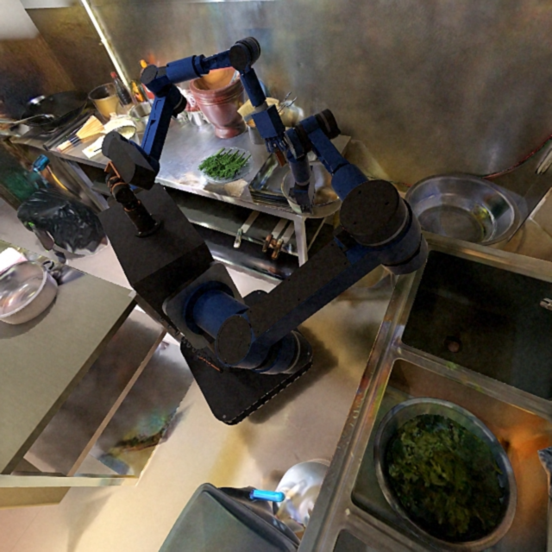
Prompt: In this picture, how far from the camera is the black trash bag located at [59, 214]?
Response: 2.109 meters

Prompt: In this picture, how far from the camera is the leafy greens located at [421, 459]?
Response: 0.870 meters

Prompt: In this picture, how far from the camera is the surface at [524, 13]?
Response: 0.987 meters

Prompt: In this picture, how far from the camera is the surface at [137, 288]?
Response: 0.643 meters

Prompt: In this picture, how far from the camera is the surface at [84, 372]?
Response: 1.054 meters

Prompt: In this picture, how far from the camera is the surface at [384, 389]?
Response: 0.863 meters

